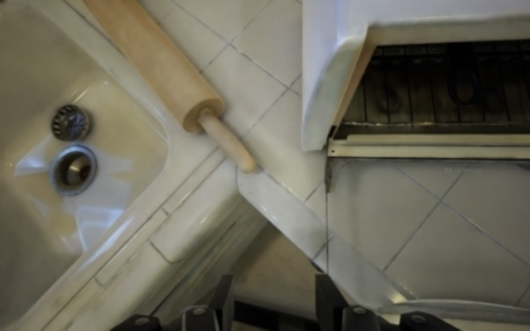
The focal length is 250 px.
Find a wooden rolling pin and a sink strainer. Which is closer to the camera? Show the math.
Wooden rolling pin: pixel (199, 116), depth ≈ 29.7 cm
Sink strainer: pixel (60, 117), depth ≈ 58.4 cm
Depths: 29.7 < 58.4
Closer: wooden rolling pin
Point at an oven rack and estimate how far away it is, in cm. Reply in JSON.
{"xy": [465, 122], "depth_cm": 22.5}
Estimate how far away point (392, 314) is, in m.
0.228
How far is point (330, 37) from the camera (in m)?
0.128
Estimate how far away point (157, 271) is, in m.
0.300
